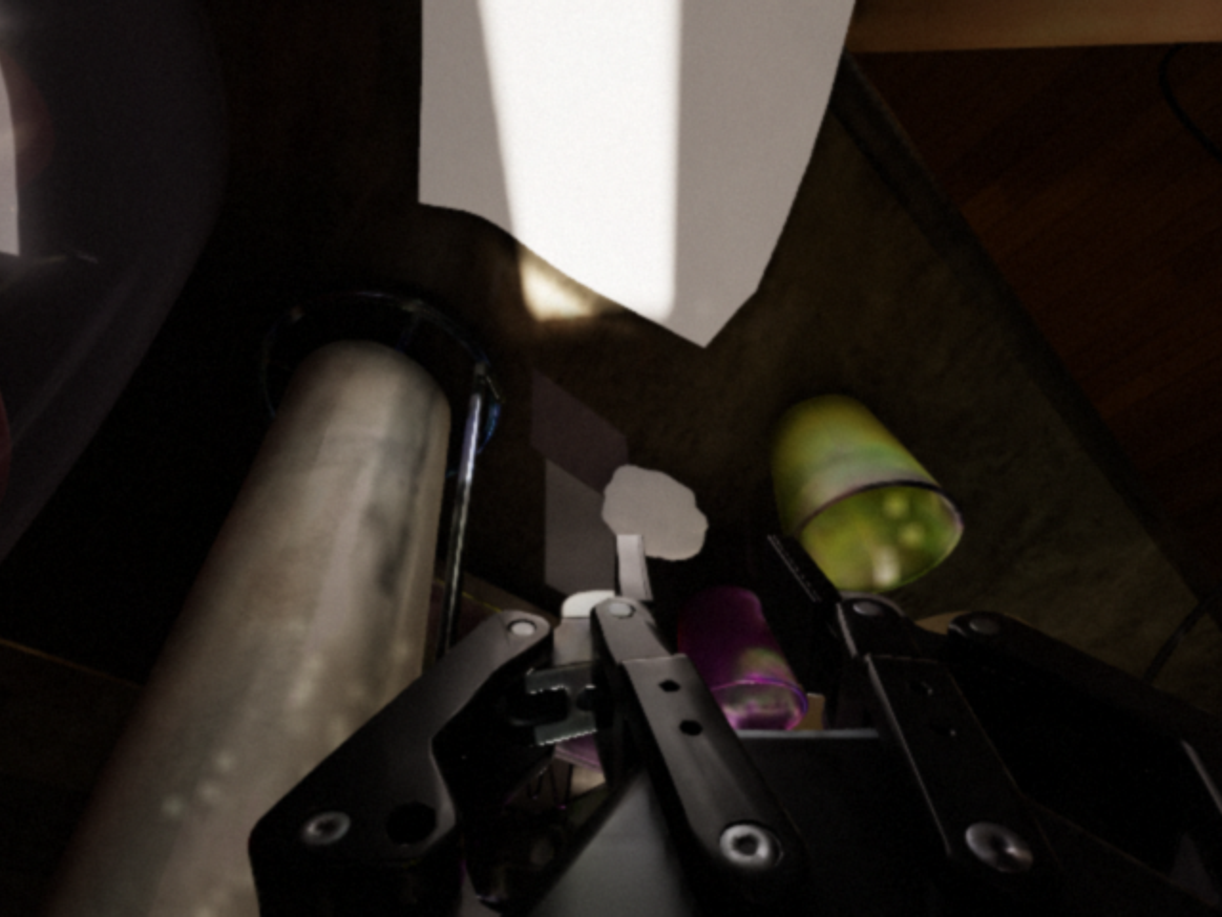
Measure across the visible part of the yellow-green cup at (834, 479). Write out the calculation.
Real span: about 10.7 cm
Edge pixels: (777, 421), (924, 572)
Apparent span = sqrt((924 - 777)^2 + (572 - 421)^2) = 211 px
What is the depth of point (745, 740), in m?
0.091
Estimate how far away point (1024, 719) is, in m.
0.118
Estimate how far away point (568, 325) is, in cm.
33.0
